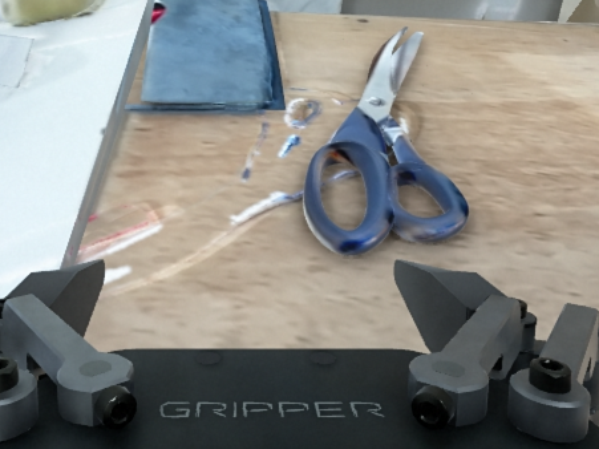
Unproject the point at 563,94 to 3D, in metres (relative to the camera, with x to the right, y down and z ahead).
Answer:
(0.170, -0.086, 0.408)

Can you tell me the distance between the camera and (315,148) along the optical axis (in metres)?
0.344

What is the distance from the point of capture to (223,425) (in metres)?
0.087

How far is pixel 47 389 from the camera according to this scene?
3.66 inches

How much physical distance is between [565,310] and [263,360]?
0.185 ft

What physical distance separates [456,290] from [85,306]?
0.318 feet

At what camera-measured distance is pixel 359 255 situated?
29.0 cm

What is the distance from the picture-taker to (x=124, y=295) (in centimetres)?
25.8

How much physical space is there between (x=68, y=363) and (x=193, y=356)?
0.94 inches

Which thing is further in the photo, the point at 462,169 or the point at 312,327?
the point at 462,169

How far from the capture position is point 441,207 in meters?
0.313

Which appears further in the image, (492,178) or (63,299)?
(492,178)

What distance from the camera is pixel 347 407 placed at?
0.308 feet

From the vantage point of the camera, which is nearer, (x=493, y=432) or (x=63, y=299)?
(x=493, y=432)

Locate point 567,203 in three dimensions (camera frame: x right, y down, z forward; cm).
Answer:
(13.7, -1.2, 33.1)

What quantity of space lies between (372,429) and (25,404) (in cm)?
4.8

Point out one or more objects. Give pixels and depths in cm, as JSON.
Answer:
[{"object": "blue-handled scissors", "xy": [359, 142], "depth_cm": 32.9}, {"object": "flat blue slab", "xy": [186, 68], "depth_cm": 36.7}]

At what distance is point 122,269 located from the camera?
0.268 meters
